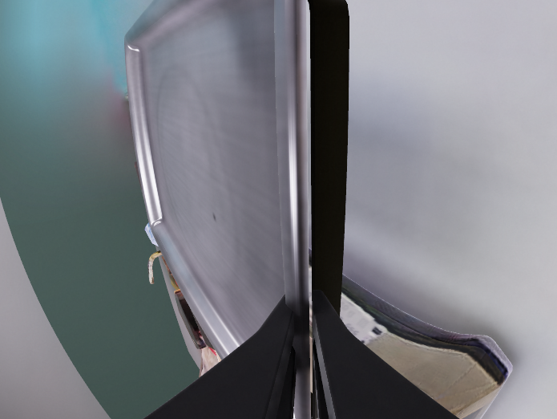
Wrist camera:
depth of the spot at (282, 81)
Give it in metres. I'd say 0.064 metres.
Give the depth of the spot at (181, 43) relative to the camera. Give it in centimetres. 17.6 centimetres from the camera.
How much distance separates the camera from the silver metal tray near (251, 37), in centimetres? The camera is 10.4 centimetres from the silver metal tray near (251, 37).
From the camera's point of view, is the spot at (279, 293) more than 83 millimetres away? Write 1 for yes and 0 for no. 1
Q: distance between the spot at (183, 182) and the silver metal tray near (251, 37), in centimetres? Looks like 15.6 centimetres.
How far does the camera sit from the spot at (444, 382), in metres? The spot at (444, 382) sits about 0.176 metres away.
